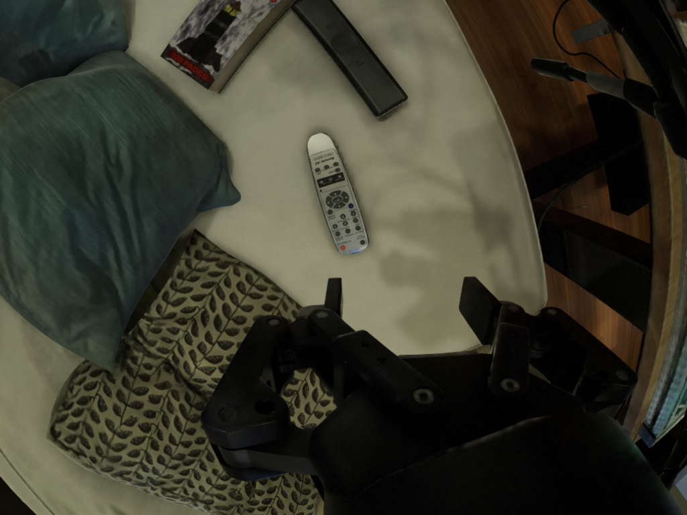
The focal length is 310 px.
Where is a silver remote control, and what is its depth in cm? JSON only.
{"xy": [350, 237], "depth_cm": 40.4}
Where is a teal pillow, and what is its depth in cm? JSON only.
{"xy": [74, 265], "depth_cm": 24.2}
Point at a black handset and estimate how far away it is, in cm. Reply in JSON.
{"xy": [372, 76], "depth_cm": 32.1}
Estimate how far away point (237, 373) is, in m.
0.083
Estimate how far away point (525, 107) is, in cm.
78.1
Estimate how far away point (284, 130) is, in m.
0.369
